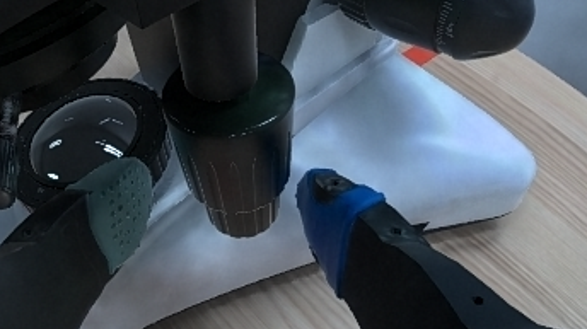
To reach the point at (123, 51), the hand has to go left.
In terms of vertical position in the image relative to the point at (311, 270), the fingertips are further up.
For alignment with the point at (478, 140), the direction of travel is right.
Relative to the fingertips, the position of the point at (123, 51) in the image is higher.
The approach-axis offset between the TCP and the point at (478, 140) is 6.4 cm.
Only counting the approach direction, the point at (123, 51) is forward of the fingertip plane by 21.8 cm.
